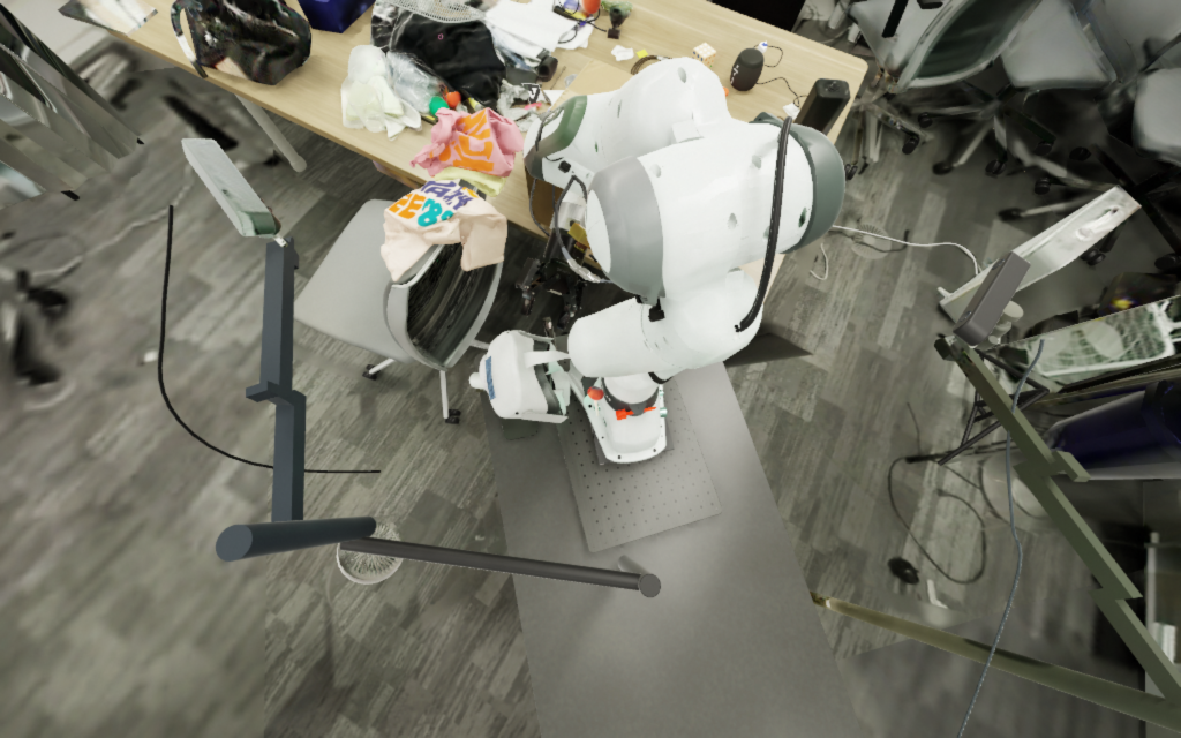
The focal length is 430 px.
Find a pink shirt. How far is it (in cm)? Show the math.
Pixel: (495, 135)
Edge pixels: (466, 113), (466, 169)
Apparent span = 169 - 113 = 56 px
True span ≈ 11.3 cm
Distance from the camera = focal length · true span / apparent span = 430 · 11.3 / 56 = 86.8 cm
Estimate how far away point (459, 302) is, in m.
1.31
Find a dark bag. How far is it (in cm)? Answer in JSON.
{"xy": [283, 37], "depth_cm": 130.4}
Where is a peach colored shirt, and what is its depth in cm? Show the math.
Pixel: (408, 220)
Edge pixels: (385, 235), (506, 217)
Apparent span = √((506 - 385)² + (235 - 217)²) = 122 px
True span ≈ 23.9 cm
Distance from the camera = focal length · true span / apparent span = 430 · 23.9 / 122 = 84.2 cm
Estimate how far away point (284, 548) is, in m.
0.47
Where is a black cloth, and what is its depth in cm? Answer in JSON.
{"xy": [456, 52], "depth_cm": 136.5}
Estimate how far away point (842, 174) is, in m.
0.34
